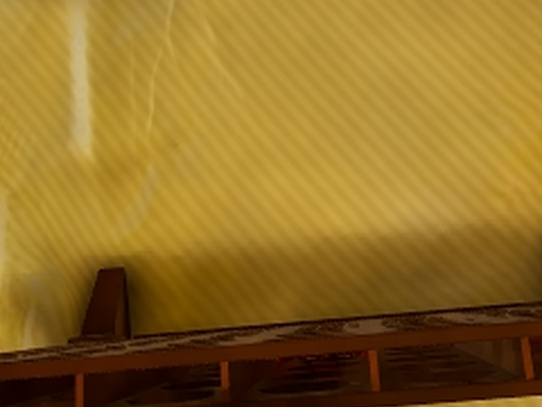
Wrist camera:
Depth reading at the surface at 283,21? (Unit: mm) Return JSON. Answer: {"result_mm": 421}
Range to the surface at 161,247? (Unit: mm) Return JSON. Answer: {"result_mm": 423}
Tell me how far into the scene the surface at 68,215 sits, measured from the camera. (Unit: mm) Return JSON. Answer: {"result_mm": 416}
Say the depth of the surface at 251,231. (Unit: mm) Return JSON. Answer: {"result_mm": 415}
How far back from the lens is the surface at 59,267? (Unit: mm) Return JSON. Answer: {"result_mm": 403}
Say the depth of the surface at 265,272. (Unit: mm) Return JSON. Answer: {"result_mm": 409}
